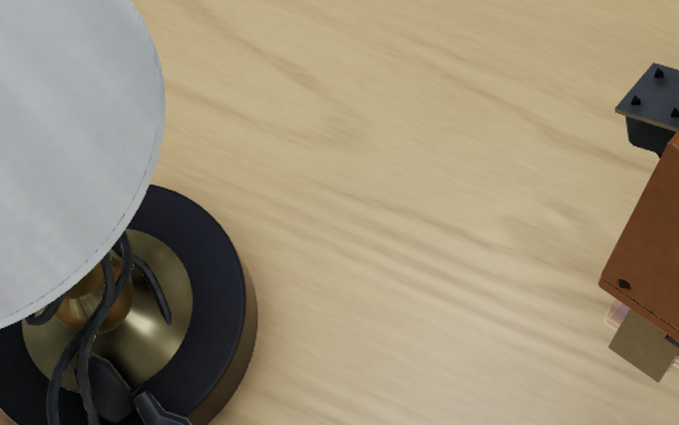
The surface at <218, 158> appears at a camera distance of 79.2 cm.
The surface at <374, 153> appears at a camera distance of 77.8 cm.
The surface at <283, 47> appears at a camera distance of 81.0 cm.
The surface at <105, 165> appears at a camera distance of 52.7 cm.
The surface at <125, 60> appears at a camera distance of 53.6 cm.
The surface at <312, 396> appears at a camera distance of 73.5 cm.
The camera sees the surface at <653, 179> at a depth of 48.2 cm.
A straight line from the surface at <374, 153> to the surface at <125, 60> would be 25.7 cm long.
